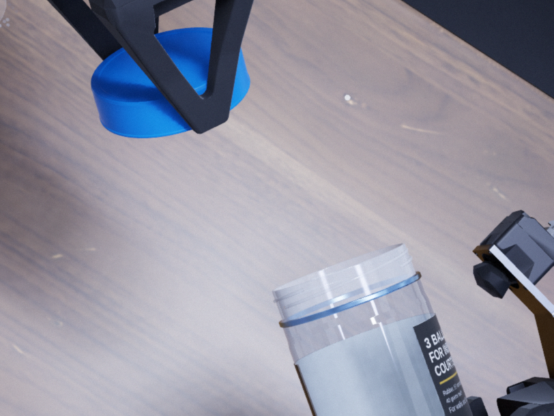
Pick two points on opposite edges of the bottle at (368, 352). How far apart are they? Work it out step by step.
Real size: about 6.2 cm
Edge pixels: (299, 378), (440, 326)
Apparent size = sqrt((440 - 299)^2 + (378 - 326)^2) = 150 px
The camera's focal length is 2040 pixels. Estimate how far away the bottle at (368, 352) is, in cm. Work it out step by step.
Depth = focal length * real size / apparent size = 2040 * 6.2 / 150 = 84.3 cm
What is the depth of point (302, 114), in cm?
109.4
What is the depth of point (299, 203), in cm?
108.1
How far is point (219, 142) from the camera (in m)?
1.089
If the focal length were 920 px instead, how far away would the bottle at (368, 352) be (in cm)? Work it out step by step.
Depth = focal length * real size / apparent size = 920 * 6.2 / 150 = 38.0 cm
